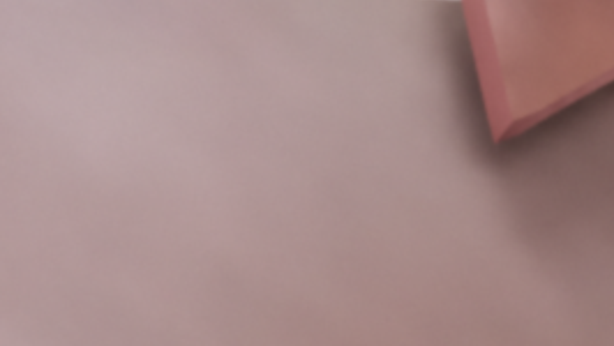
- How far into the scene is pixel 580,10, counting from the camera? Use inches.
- Roughly 12 in.
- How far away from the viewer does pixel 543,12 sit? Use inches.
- Roughly 11 in.
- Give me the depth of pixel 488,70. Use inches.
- Roughly 11 in.
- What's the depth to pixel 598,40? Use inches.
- Roughly 12 in.
